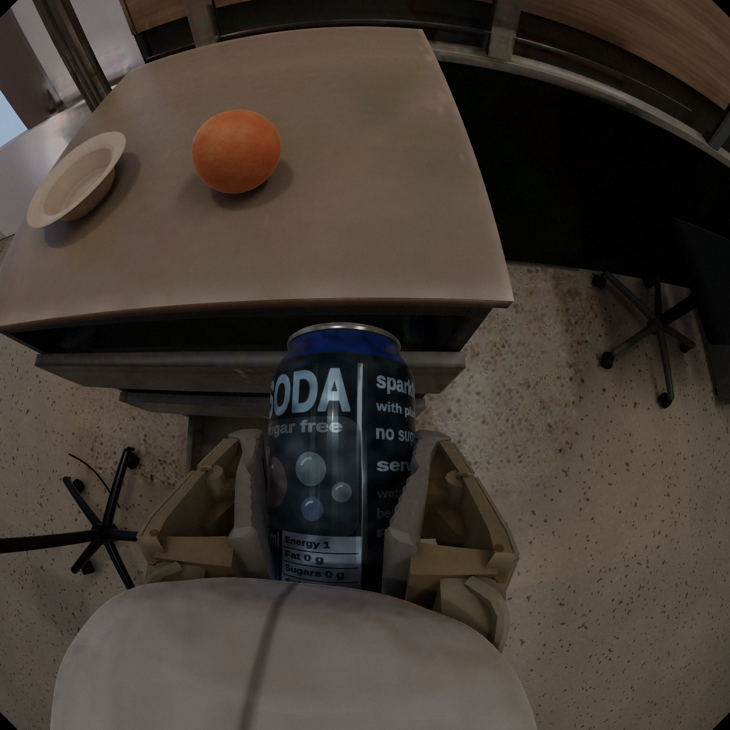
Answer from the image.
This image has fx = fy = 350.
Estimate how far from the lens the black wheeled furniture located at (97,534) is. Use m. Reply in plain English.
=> The black wheeled furniture located at (97,534) appears at a camera distance of 0.749 meters.
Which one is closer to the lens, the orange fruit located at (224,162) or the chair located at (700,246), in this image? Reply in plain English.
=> Comparing the orange fruit located at (224,162) with the chair located at (700,246), the nearer to the camera is the orange fruit.
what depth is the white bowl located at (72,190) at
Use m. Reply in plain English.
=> Looking through the camera, the white bowl located at (72,190) is about 0.298 meters away.
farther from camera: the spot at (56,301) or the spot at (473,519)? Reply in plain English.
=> Between the spot at (56,301) and the spot at (473,519), the one lying at greater depth is the spot at (56,301).
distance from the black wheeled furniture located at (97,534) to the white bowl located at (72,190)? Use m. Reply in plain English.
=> A straight line from the black wheeled furniture located at (97,534) to the white bowl located at (72,190) would be 0.974 meters long.
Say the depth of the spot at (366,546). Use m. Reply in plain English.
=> The spot at (366,546) is at a depth of 0.110 meters.
